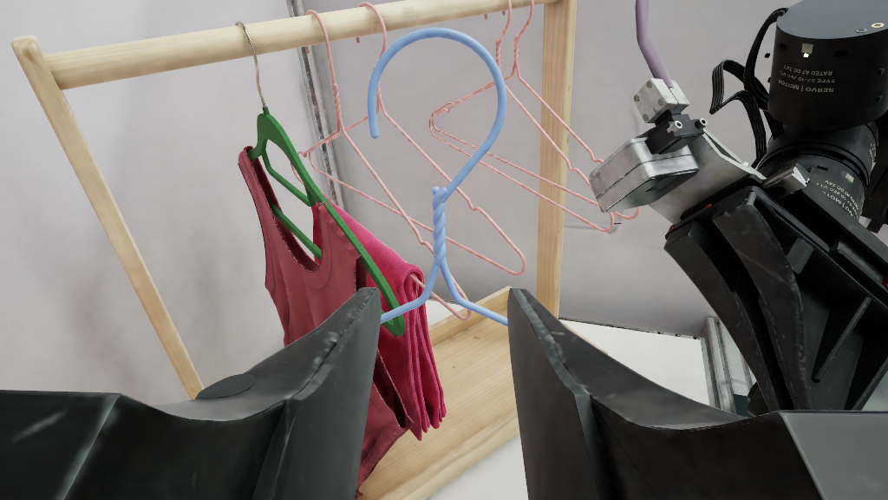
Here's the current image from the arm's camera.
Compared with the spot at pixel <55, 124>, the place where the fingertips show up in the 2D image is lower.
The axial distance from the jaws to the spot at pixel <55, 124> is 21 cm.
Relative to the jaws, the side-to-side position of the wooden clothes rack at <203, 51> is 19 cm to the left.
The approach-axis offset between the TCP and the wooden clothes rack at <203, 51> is 29 cm.
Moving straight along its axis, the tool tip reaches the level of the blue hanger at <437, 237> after 5 cm.
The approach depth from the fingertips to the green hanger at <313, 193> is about 21 cm.
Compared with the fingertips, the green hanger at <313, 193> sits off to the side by 11 cm to the left.
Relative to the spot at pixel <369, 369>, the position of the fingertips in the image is higher.
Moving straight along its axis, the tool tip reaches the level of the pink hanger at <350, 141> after 29 cm.
